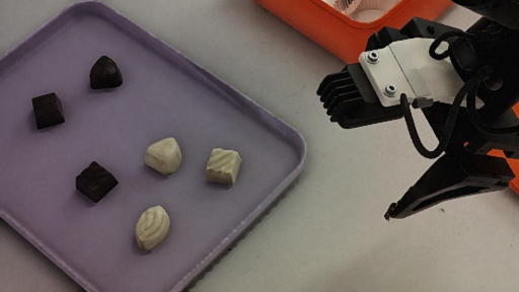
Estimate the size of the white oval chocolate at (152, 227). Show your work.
Real size ≈ 3.4 cm
Edges: (136, 243), (166, 214)
Size in the image = √((166 − 136)² + (243 − 214)²) = 42 px
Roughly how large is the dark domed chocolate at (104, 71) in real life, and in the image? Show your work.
Real size ≈ 3.0 cm
Edges: (103, 55), (106, 88)
Size in the image = √((106 − 103)² + (88 − 55)²) = 33 px
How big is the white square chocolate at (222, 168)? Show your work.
Real size ≈ 2.8 cm
Edges: (220, 182), (226, 150)
Size in the image = √((226 − 220)² + (182 − 150)²) = 33 px
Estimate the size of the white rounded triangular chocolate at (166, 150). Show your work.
Real size ≈ 3.1 cm
Edges: (156, 169), (174, 137)
Size in the image = √((174 − 156)² + (169 − 137)²) = 37 px
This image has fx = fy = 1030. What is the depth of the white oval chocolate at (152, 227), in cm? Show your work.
Depth = focal length × real size / size in the image = 1030 × 3.4 / 42 = 83.4 cm
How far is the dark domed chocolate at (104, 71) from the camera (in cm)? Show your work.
Depth = focal length × real size / size in the image = 1030 × 3.0 / 33 = 93.6 cm
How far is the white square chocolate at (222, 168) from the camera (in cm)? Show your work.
Depth = focal length × real size / size in the image = 1030 × 2.8 / 33 = 87.4 cm
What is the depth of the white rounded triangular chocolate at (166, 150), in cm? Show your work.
Depth = focal length × real size / size in the image = 1030 × 3.1 / 37 = 86.3 cm
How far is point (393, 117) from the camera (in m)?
0.64
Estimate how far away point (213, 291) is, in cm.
81.8
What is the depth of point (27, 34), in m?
1.01
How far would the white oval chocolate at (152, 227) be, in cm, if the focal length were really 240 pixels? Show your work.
Depth = focal length × real size / size in the image = 240 × 3.4 / 42 = 19.4 cm
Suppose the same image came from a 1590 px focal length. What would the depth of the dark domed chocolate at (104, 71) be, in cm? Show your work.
Depth = focal length × real size / size in the image = 1590 × 3.0 / 33 = 144.5 cm
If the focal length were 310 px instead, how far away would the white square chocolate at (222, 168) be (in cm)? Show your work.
Depth = focal length × real size / size in the image = 310 × 2.8 / 33 = 26.3 cm
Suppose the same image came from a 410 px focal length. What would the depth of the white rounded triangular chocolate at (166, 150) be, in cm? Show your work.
Depth = focal length × real size / size in the image = 410 × 3.1 / 37 = 34.4 cm
